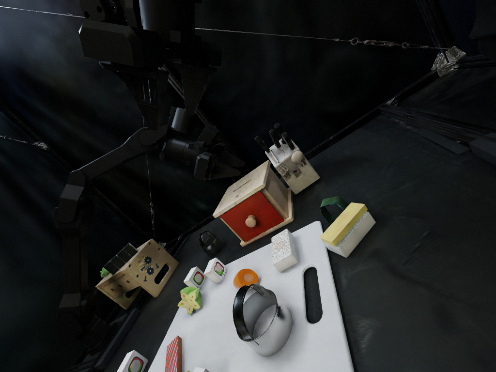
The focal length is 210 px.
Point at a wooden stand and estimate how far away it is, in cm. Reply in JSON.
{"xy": [147, 269], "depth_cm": 62.2}
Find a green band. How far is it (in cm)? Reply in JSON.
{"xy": [339, 200], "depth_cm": 32.9}
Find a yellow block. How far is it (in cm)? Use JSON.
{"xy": [329, 238], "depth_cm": 28.4}
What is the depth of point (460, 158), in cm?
28.9
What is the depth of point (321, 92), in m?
0.600
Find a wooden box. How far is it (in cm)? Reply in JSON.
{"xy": [262, 195], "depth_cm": 42.9}
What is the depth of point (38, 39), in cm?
67.0
